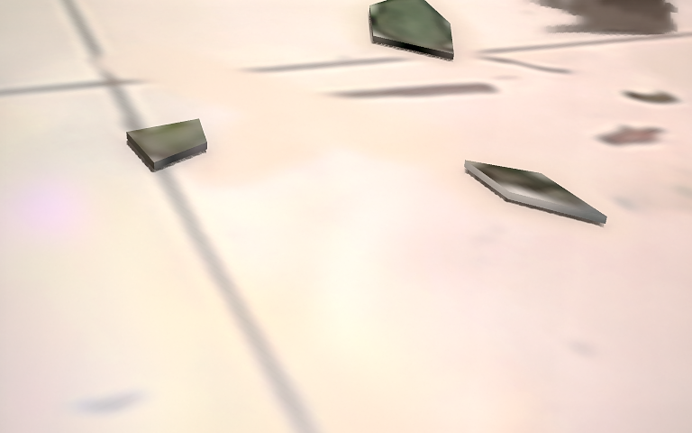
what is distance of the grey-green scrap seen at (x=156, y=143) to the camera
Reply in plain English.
Roughly 25 centimetres.
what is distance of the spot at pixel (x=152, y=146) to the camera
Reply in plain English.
Roughly 25 centimetres.
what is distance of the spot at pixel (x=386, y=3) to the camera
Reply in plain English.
Roughly 36 centimetres.
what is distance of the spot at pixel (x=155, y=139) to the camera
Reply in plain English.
Roughly 25 centimetres.
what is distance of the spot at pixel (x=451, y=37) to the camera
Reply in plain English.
Roughly 33 centimetres.
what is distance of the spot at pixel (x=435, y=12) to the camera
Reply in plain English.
Roughly 36 centimetres.
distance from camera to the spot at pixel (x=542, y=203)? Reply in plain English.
Approximately 23 centimetres.
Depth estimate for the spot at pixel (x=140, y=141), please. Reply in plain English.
Close to 25 centimetres.
